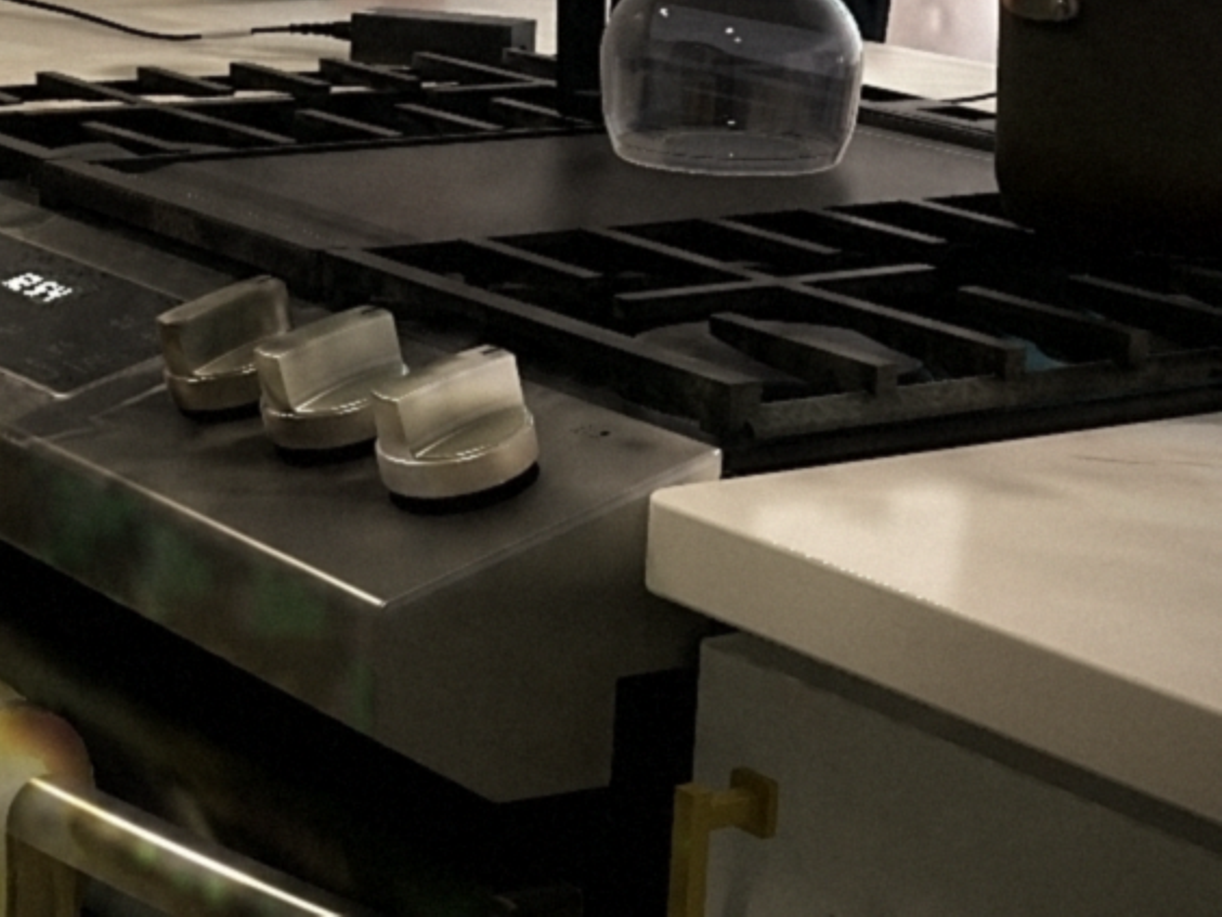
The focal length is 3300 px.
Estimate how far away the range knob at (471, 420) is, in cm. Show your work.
Physical size ≈ 5.0 cm
Endpoints: (375, 450), (524, 404)
Size in pixels = √((524 - 375)² + (450 - 404)²) = 156 px
Depth = focal length · physical size / size in pixels = 3300 · 5.0 / 156 = 105.8 cm
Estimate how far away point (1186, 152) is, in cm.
129.3
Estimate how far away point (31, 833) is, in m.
1.156
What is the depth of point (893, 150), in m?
1.605
